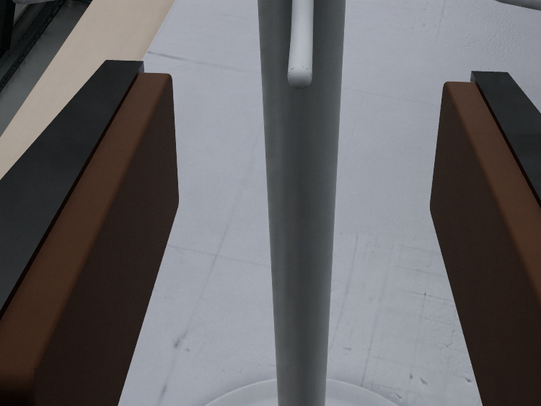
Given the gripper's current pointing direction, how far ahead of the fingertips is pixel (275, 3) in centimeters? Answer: 8.2 cm
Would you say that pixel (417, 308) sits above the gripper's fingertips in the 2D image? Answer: no
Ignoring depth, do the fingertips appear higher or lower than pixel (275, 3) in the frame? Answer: lower
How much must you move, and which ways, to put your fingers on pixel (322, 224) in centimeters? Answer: 0.2 cm right, then 7.2 cm down, then 11.0 cm forward
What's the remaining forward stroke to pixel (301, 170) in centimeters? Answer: 9.9 cm
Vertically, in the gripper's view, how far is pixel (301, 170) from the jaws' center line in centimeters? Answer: 5.1 cm down
